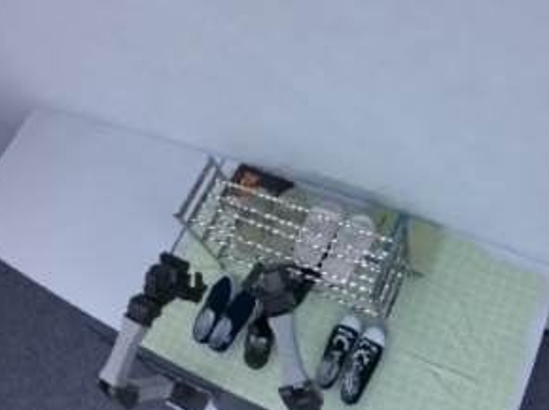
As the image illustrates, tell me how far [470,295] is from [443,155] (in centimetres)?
52.6

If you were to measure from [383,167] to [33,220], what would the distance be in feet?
5.442

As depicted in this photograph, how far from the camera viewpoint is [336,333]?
1.470 m

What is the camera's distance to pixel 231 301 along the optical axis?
1.607 m

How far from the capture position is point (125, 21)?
1378 mm

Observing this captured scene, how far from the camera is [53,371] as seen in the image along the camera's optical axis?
256.4 cm

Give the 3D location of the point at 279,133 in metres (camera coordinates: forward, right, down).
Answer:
(1.580, 0.013, -0.239)

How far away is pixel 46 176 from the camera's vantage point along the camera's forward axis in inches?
87.88

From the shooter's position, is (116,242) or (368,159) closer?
(368,159)

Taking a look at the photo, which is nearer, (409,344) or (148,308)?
(148,308)

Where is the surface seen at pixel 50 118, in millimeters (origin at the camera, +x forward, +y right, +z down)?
(2445, -1250, -506)

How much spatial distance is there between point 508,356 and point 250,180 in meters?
1.136

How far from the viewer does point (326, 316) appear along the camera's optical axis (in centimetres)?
155.6

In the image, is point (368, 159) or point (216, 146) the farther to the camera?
point (216, 146)

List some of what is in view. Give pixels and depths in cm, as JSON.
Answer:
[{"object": "dark blue slip-on shoe", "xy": [205, 316], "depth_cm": 164.3}, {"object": "black sneaker", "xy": [260, 356], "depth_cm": 147.3}, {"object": "metal shoe rack", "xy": [406, 256], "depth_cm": 140.0}, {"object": "black canvas shoe", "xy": [343, 348], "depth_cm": 140.8}]

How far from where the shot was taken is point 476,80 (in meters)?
0.940

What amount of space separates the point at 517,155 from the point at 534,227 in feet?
1.148

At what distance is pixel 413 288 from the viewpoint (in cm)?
152.5
